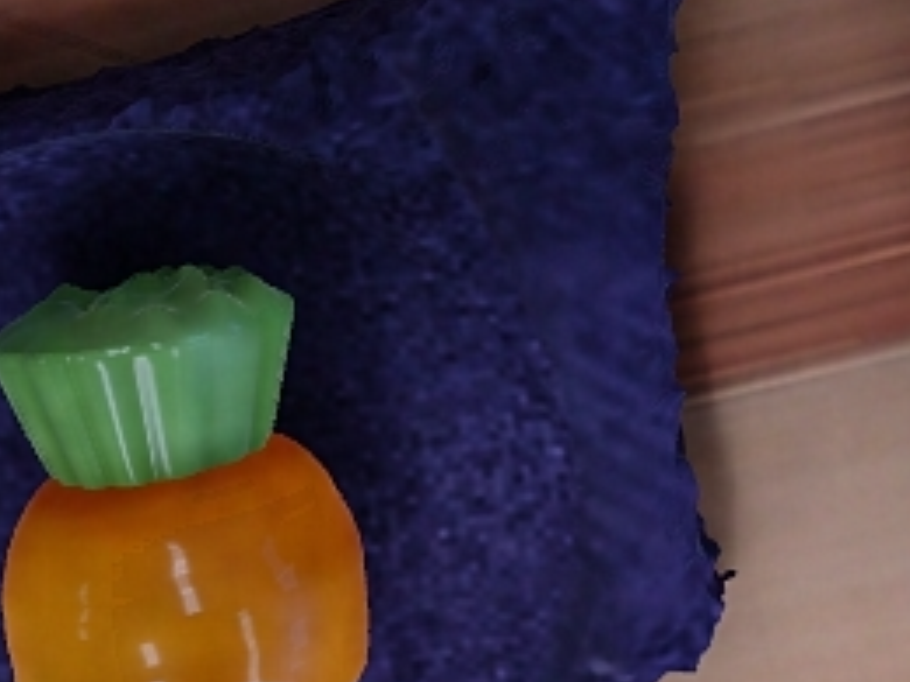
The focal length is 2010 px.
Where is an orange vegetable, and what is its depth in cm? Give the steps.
Location: (152, 543)
Edge pixels: (14, 535), (328, 473)
Apparent size = √((328 − 14)² + (535 − 473)²) = 320 px
True size ≈ 3.2 cm
Distance = focal length × true size ÷ apparent size = 2010 × 3.2 ÷ 320 = 20.1 cm
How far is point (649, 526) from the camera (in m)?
0.230
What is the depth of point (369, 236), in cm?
22.1
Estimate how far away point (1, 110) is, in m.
0.221
